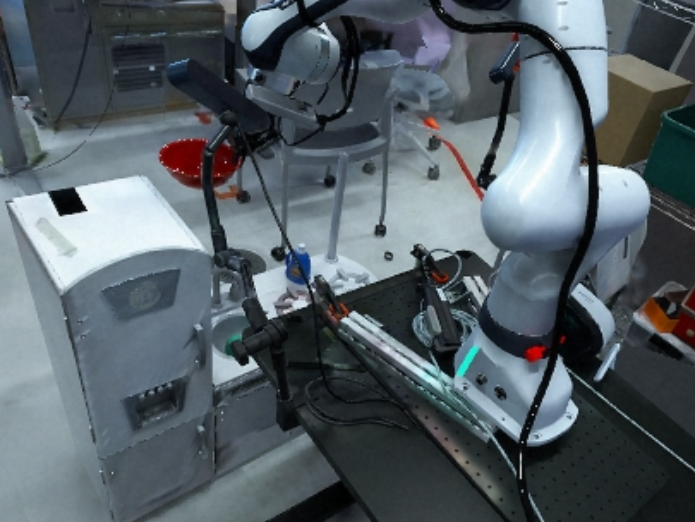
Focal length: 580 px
line length the toy cupboard door seen at 256,418 to the toy fridge door seen at 119,320 (metres) ... 0.59
the toy cupboard door seen at 256,418 z-depth (metres) ... 1.52
sensor-to-toy freezer door seen at 148,485 distance (metres) ... 1.40
point 225,442 → the toy freezer door seen at 148,485 length (metres) ... 0.20
